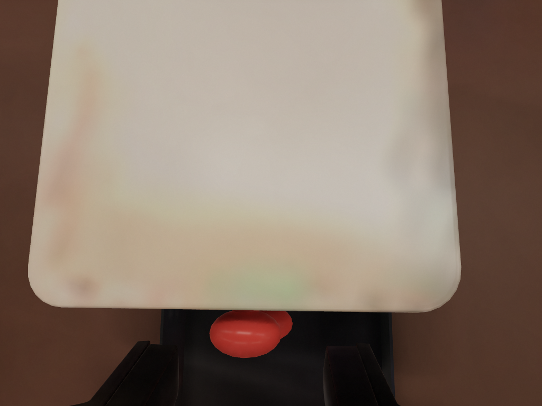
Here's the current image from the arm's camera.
hand-frame displacement to point <292, 388> (mm; positive means left and up and forward): [-17, -61, +92]
hand-frame displacement to point <21, 247> (mm; use signs: + is left and up and forward): [+174, +12, +146]
hand-frame displacement to point <421, 363> (mm; use signs: + is left and up and forward): [-95, -48, +98]
